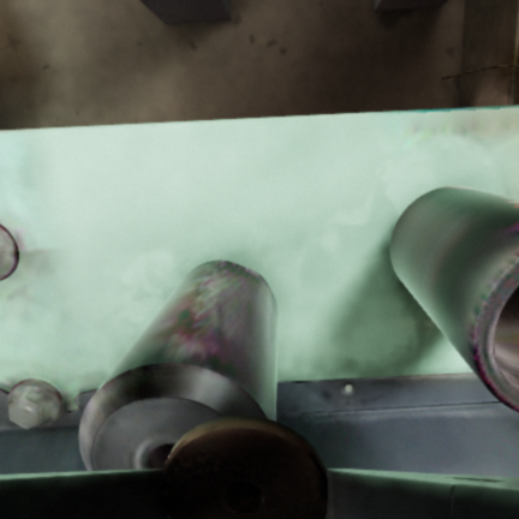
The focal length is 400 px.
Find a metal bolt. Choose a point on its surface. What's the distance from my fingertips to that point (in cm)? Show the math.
Where the fingertips would meet: at (258, 490), depth ≈ 7.7 cm
Metal bolt: at (29, 405), depth ≈ 19.8 cm
Ahead = object depth − fingertip depth = 19.8 − 7.7 = 12.1 cm
Right of the fingertips ≈ -12.2 cm
Down from the fingertips ≈ 2.8 cm
Distance = √(ahead² + right² + down²) = √(12.1² + (-12.2)² + 2.8²) = 17.4 cm
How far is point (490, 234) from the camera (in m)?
0.111
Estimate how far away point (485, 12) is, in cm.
74.5
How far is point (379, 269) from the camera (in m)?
0.189
